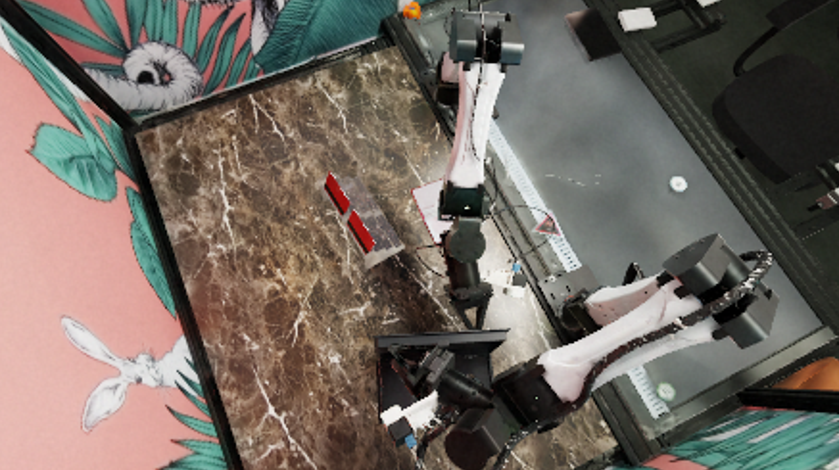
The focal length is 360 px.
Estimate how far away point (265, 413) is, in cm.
73.0
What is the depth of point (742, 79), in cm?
131.8
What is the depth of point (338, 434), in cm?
72.5
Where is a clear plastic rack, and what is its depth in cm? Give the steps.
Pixel: (388, 244)
Edge pixels: (344, 176), (385, 258)
Size in pixels = sqrt((385 - 344)^2 + (258 - 176)^2) = 92 px
True size: about 21.2 cm
Distance = focal length * true size / size in pixels = 360 * 21.2 / 92 = 83.0 cm
